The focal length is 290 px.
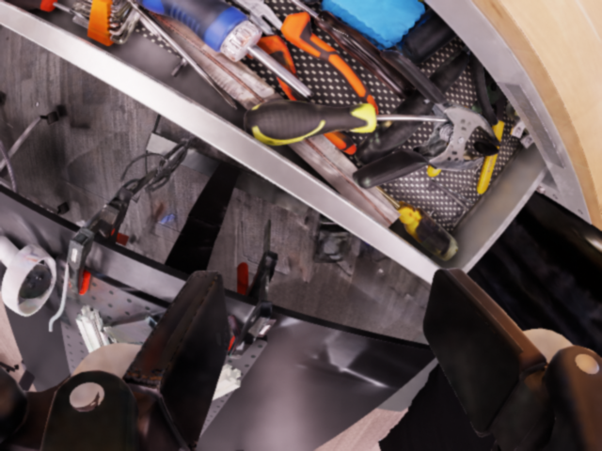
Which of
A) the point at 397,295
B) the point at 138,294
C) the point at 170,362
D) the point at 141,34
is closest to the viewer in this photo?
the point at 170,362

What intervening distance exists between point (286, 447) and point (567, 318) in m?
0.904

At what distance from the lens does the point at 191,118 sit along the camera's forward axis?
0.163 metres

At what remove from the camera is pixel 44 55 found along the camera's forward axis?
676mm

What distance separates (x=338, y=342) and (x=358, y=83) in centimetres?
33.2

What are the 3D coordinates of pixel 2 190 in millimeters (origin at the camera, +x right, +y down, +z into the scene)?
(-392, -46, 233)

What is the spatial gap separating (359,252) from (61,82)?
1.427 m

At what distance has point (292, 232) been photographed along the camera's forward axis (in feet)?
3.745

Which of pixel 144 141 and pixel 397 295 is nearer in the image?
pixel 144 141

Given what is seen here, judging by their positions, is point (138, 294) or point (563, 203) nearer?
point (563, 203)

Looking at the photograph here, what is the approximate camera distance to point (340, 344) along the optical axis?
38.8 cm

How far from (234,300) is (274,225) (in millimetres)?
793

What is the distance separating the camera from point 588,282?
1.739 feet

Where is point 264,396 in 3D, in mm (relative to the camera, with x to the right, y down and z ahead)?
(-63, 297, 442)

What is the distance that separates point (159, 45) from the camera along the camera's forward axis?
18.1 centimetres

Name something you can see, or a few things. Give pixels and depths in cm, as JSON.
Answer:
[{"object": "dark fluted screwdriver", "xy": [404, 86], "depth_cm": 19.6}, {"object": "hand controller", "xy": [19, 274], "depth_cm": 20.6}, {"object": "orange handled pliers", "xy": [294, 34], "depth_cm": 17.7}]

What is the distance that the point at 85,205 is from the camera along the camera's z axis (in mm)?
990

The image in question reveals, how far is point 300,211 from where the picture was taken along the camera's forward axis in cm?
104.6
